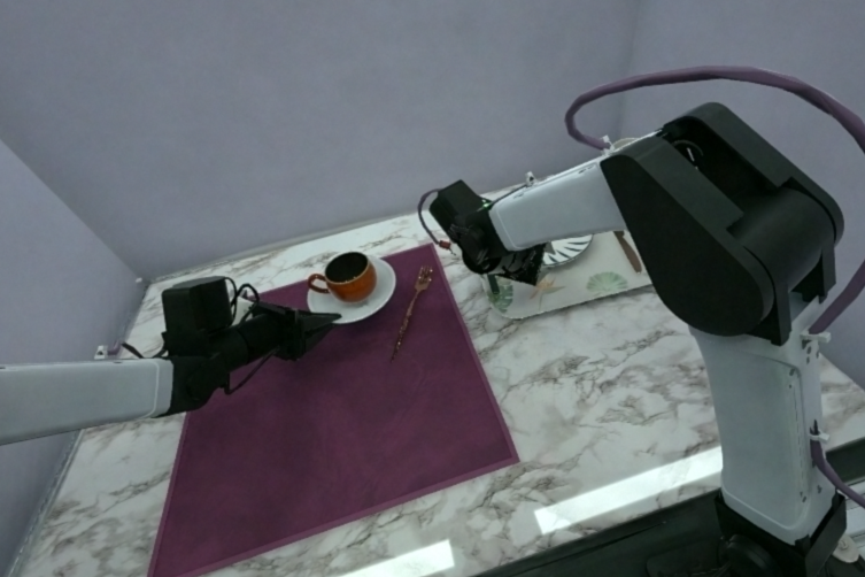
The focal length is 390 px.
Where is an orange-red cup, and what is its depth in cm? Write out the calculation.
Location: (357, 274)
Opposite edges: (328, 294), (371, 262)
Size in the image = sqrt((371 - 328)^2 + (294 - 262)^2) = 54 px
Actual size: about 8.7 cm
Depth = focal length * actual size / size in the image = 390 * 8.7 / 54 = 62.8 cm
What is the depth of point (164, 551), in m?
0.497
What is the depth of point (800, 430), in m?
0.257
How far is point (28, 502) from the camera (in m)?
0.586
